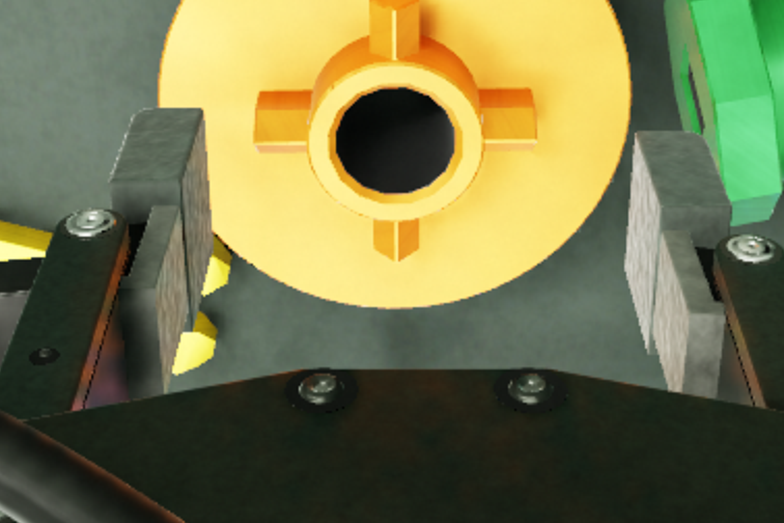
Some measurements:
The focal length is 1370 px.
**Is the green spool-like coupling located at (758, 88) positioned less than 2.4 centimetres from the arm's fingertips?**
no

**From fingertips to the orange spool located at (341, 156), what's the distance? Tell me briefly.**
roughly 2 centimetres

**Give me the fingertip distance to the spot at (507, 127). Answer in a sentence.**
I estimate 2 centimetres.

